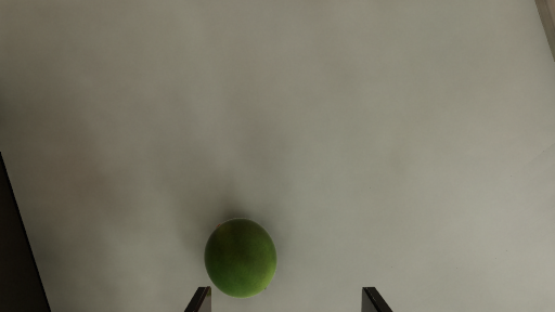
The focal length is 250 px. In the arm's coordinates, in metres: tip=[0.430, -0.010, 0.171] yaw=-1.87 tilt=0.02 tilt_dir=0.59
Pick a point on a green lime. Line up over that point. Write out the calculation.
Green lime: pixel (249, 269)
Spot straight below the gripper: (284, 244)
Offset right in the image ≈ -0.026 m
Offset up in the image ≈ 0.002 m
Image right, in the arm's axes = (cos(yaw), sin(yaw)) = (cos(-1.87), sin(-1.87)) = (-0.295, -0.956)
Image up, in the arm's axes = (-sin(yaw), cos(yaw)) = (0.956, -0.295)
Move = offset right × image right + offset up × image up = -0.026 × (-0.295, -0.956) + 0.002 × (0.956, -0.295) = (0.010, 0.024) m
Target = tip + move = (0.430, -0.010) + (0.010, 0.024) = (0.440, 0.014) m
Distance to move = √(0.010² + 0.024²) = 0.026 m
Lined up before the move (within 0.02 m)? 0.026 ≥ 0.02, so no
